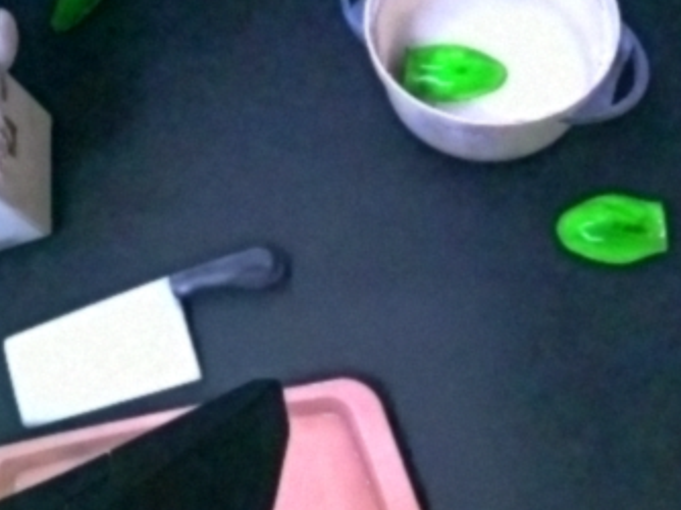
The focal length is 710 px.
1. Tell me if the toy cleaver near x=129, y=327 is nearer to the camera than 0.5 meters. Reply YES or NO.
YES
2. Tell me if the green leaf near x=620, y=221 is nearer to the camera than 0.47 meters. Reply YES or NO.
YES
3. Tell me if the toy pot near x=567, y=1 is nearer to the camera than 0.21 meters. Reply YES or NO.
NO
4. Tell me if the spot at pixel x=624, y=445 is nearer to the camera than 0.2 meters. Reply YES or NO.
NO
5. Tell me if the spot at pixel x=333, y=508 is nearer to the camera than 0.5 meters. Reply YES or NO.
YES
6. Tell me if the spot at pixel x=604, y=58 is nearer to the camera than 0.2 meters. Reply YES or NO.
NO
